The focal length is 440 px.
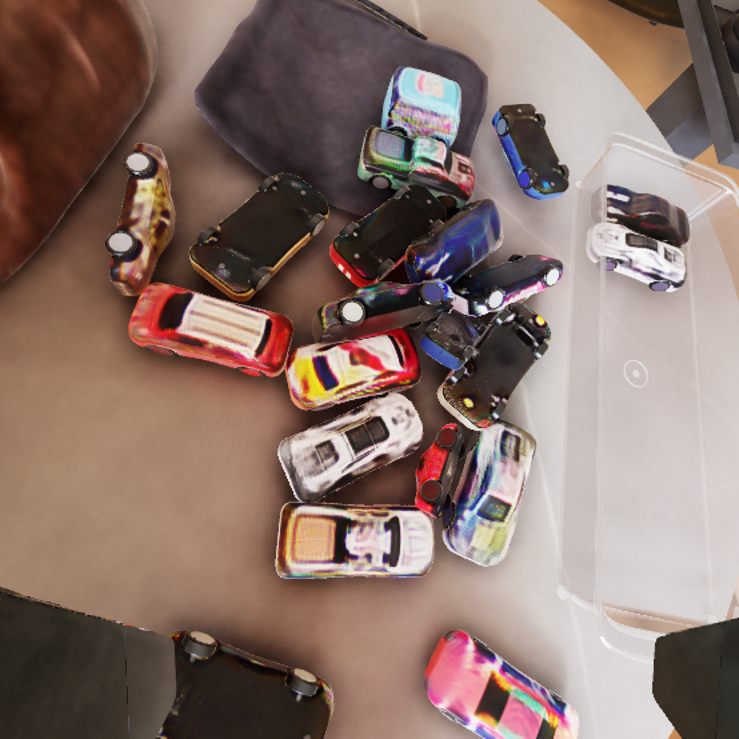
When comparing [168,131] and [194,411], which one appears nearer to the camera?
[194,411]

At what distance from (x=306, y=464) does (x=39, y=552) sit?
103 millimetres

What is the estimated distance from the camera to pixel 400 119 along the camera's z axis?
23.6 centimetres

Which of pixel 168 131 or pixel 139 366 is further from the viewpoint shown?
pixel 168 131

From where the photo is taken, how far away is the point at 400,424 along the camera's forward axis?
0.20 meters

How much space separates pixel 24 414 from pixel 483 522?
0.20 m

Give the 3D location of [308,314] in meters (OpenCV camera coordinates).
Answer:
(-0.030, -0.028, 0.219)

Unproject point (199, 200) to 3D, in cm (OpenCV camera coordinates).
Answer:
(-8.6, -8.6, 22.2)

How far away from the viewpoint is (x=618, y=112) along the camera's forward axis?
319mm

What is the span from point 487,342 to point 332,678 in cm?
16.0

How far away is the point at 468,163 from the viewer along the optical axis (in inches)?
9.51

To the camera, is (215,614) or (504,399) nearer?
(215,614)

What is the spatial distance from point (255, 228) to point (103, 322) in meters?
0.08

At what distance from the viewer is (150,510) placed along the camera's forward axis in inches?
7.12

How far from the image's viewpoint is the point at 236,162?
0.23 metres

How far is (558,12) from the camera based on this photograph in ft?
3.20

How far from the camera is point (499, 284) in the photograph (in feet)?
0.73
